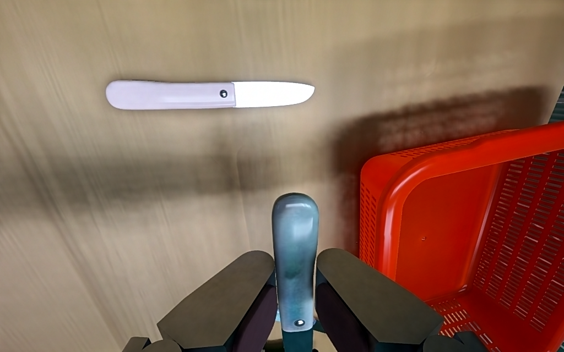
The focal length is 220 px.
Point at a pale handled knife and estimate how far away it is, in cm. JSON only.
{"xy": [270, 94], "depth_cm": 20.0}
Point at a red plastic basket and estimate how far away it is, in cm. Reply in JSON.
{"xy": [417, 197], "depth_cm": 27.9}
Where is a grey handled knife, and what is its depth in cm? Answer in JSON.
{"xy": [292, 229], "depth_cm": 10.0}
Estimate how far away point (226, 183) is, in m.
0.231
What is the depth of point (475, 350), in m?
0.073
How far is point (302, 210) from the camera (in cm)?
9.6
